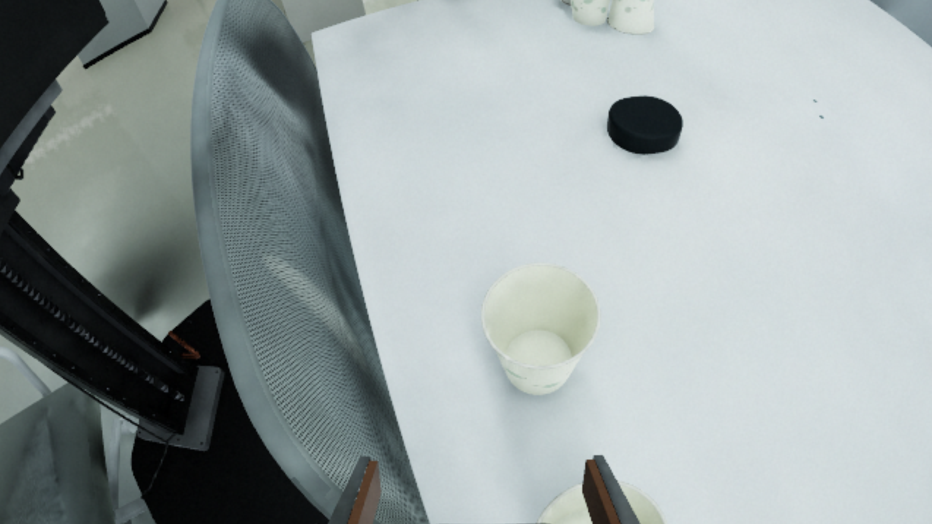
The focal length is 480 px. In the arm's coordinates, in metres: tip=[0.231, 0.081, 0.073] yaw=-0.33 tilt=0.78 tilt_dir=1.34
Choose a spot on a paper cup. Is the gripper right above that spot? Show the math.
Paper cup: pixel (546, 297)
Going straight down, the gripper lands at: (501, 511)
Offset right in the image ≈ 0.038 m
Offset up in the image ≈ 0.142 m
Image right, in the arm's axes = (cos(yaw), sin(yaw)) = (cos(-0.33), sin(-0.33)) = (0.946, -0.324)
Image up, in the arm's axes = (-sin(yaw), cos(yaw)) = (0.324, 0.946)
Move = offset right × image right + offset up × image up = 0.038 × (0.946, -0.324) + 0.142 × (0.324, 0.946) = (0.082, 0.122) m
Goal = tip + move = (0.231, 0.081) + (0.082, 0.122) = (0.313, 0.203) m
Distance to move = √(0.082² + 0.122²) = 0.147 m
Lined up (within 0.02 m)? 0.147 ≥ 0.02, so no
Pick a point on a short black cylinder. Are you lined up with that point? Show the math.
Short black cylinder: pixel (631, 133)
Going straight down, the gripper lands at: (501, 511)
Offset right in the image ≈ 0.146 m
Offset up in the image ≈ 0.337 m
Image right, in the arm's axes = (cos(yaw), sin(yaw)) = (cos(-0.33), sin(-0.33)) = (0.946, -0.324)
Image up, in the arm's axes = (-sin(yaw), cos(yaw)) = (0.324, 0.946)
Move = offset right × image right + offset up × image up = 0.146 × (0.946, -0.324) + 0.337 × (0.324, 0.946) = (0.247, 0.271) m
Goal = tip + move = (0.231, 0.081) + (0.247, 0.271) = (0.478, 0.352) m
Distance to move = √(0.247² + 0.271²) = 0.367 m
Lined up (within 0.02 m)? 0.367 ≥ 0.02, so no
